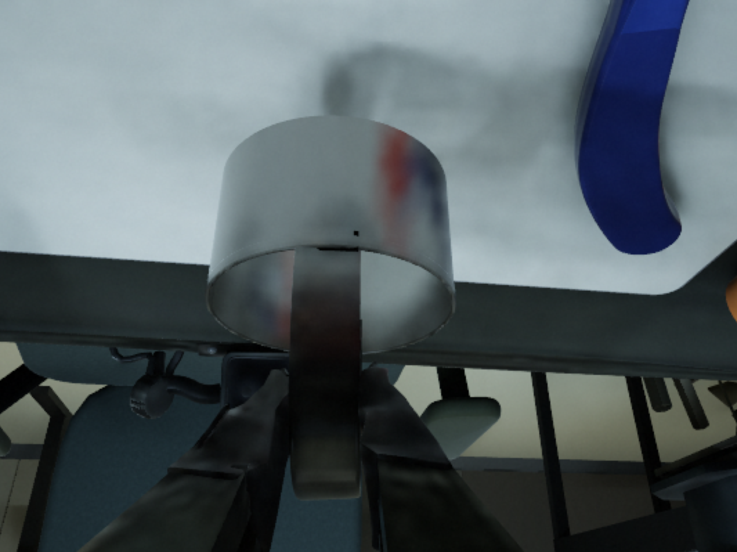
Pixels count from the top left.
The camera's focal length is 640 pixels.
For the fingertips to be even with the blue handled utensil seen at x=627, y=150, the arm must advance 98 mm.
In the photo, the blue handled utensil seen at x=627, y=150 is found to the right of the gripper.
